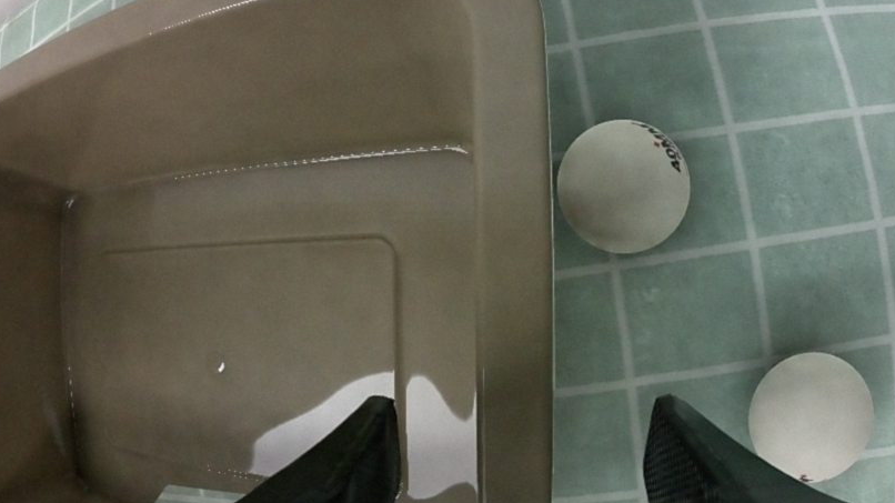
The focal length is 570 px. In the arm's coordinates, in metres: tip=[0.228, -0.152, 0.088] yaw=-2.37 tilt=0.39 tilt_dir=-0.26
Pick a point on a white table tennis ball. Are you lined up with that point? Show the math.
White table tennis ball: pixel (813, 431)
Spot straight below the gripper: (566, 377)
Gap right in the picture: about 0.074 m
Gap up in the picture: about -0.007 m
Picture right, in the arm's axes = (cos(yaw), sin(yaw)) = (cos(-2.37), sin(-2.37)) = (-0.717, -0.697)
Picture up, in the arm's axes = (-sin(yaw), cos(yaw)) = (0.697, -0.717)
Move = gap right * picture right + gap up * picture up = 0.074 * (-0.717, -0.697) + (-0.007) * (0.697, -0.717) = (-0.058, -0.047) m
Goal = tip + move = (0.228, -0.152) + (-0.058, -0.047) = (0.170, -0.199) m
Length of the move = sqrt((-0.058)^2 + (-0.047)^2) = 0.075 m
Lined up (within 0.02 m)? 0.075 >= 0.02, so no
